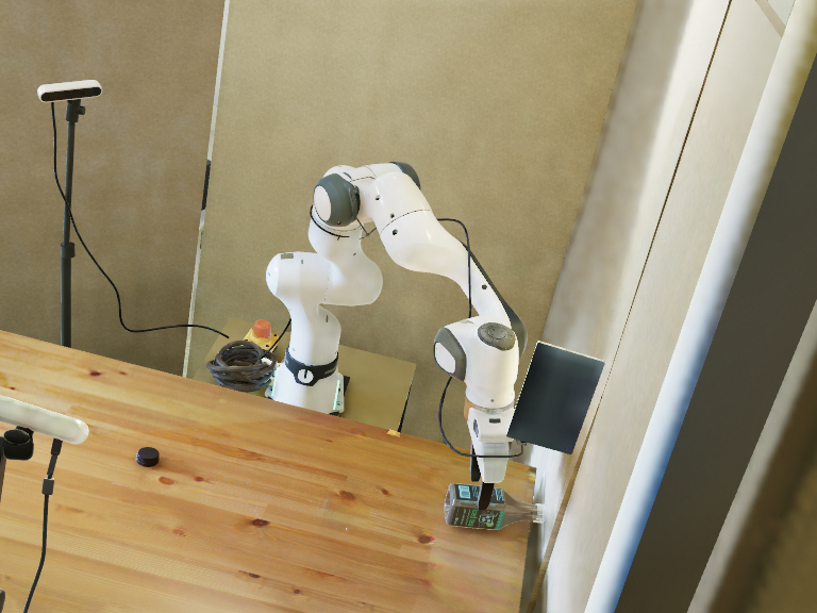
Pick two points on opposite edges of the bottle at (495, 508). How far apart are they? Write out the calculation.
True size ≈ 19.4 cm
Opposite edges: (444, 503), (545, 514)
Apparent size = √((545 − 444)² + (514 − 503)²) = 102 px
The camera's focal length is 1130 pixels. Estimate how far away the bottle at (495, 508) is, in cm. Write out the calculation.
Depth = focal length × true size / apparent size = 1130 × 19.4 / 102 = 214.9 cm
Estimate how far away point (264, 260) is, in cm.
299.5
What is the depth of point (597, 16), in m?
2.612
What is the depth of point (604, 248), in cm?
230.7
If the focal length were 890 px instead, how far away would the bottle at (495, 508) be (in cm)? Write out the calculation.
Depth = focal length × true size / apparent size = 890 × 19.4 / 102 = 169.3 cm
